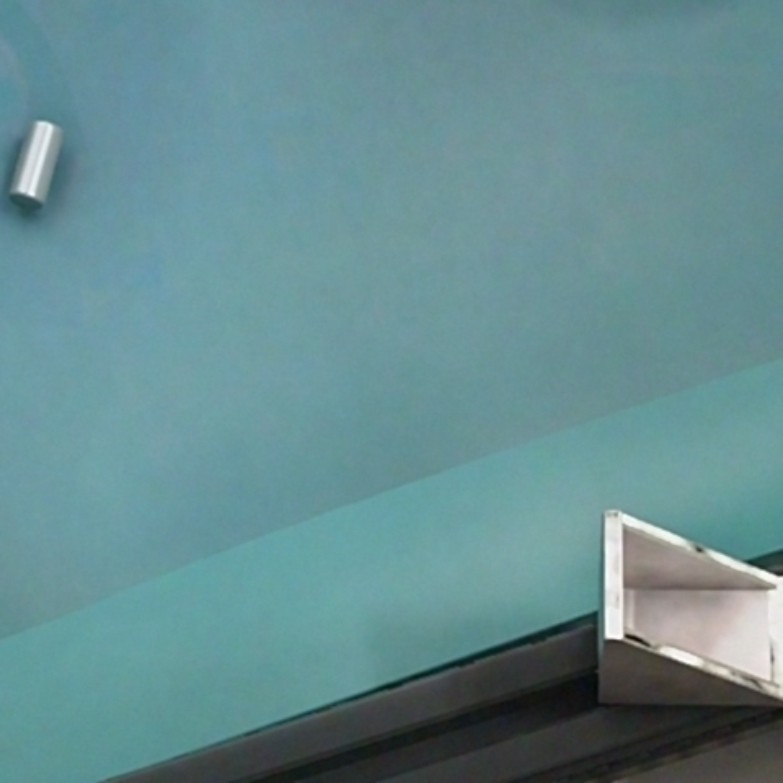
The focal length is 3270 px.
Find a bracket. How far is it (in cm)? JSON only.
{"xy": [703, 599], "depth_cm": 47.6}
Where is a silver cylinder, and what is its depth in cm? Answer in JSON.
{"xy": [38, 163], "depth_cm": 53.2}
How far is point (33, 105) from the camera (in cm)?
54.3
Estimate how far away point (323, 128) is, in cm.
53.6
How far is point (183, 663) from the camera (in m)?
0.504
